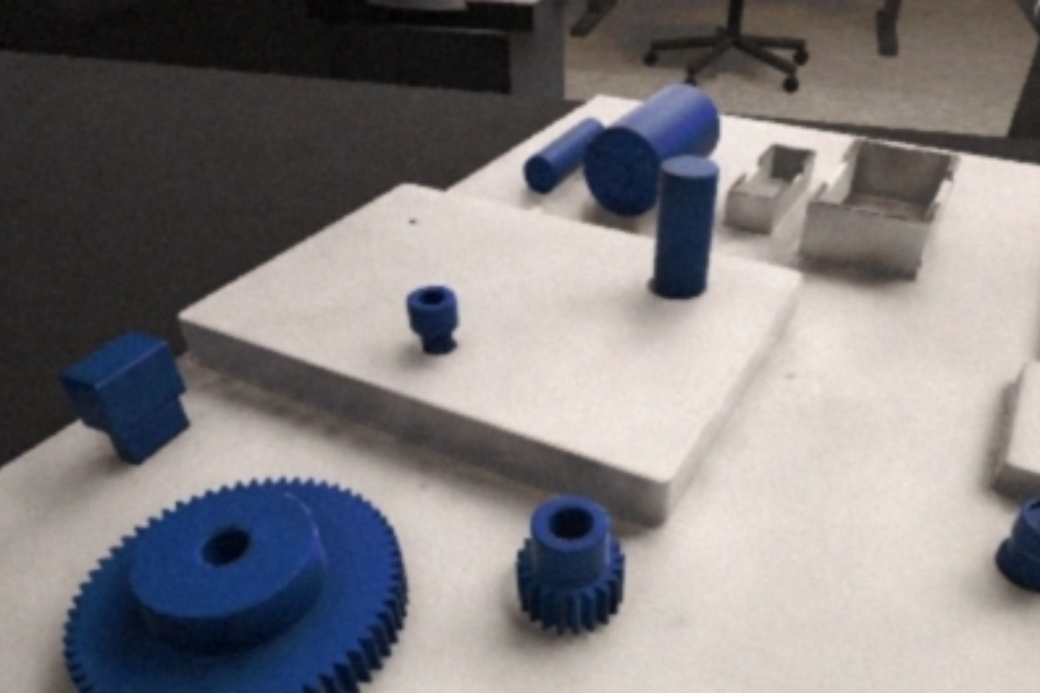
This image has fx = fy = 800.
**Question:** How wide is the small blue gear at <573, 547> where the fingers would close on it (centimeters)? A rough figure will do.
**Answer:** Probably around 2 cm.

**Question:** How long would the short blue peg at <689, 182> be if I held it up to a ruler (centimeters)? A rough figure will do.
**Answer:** I make the short blue peg at <689, 182> about 4 cm.

